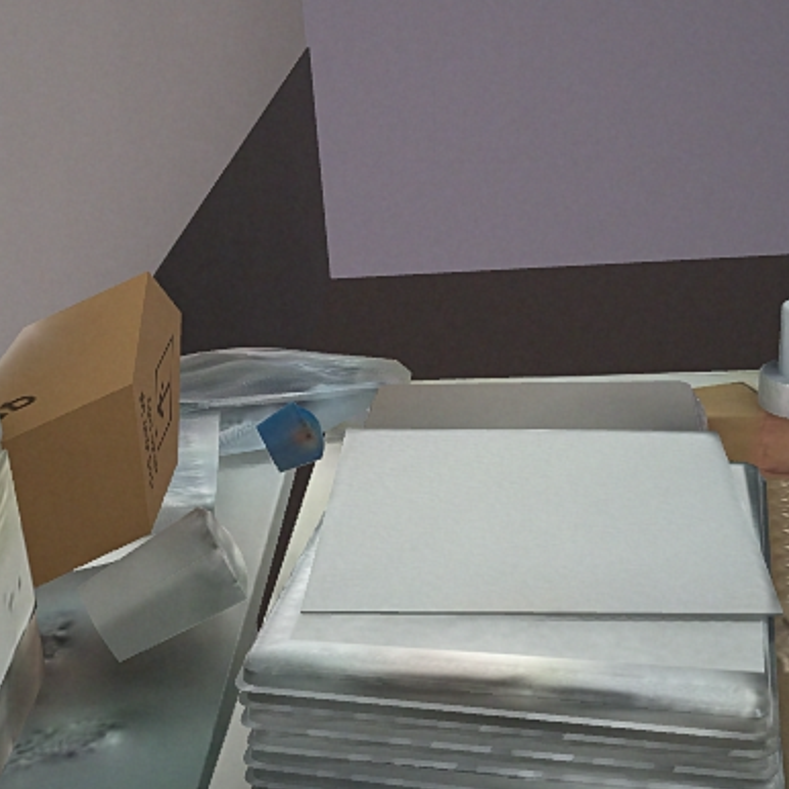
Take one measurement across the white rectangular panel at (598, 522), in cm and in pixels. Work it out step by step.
Real span ≈ 19.4 cm
Edges: (323, 522), (750, 522)
Span in the image = 750 - 323 = 427 px
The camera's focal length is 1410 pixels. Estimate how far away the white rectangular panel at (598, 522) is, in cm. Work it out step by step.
Distance from the camera = focal length * real span / span in the image = 1410 * 19.4 / 427 = 64.1 cm
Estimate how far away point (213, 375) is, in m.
1.045
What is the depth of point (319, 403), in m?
1.016
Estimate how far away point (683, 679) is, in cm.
53.0
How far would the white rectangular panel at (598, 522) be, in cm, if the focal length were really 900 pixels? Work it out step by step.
Distance from the camera = focal length * real span / span in the image = 900 * 19.4 / 427 = 40.9 cm
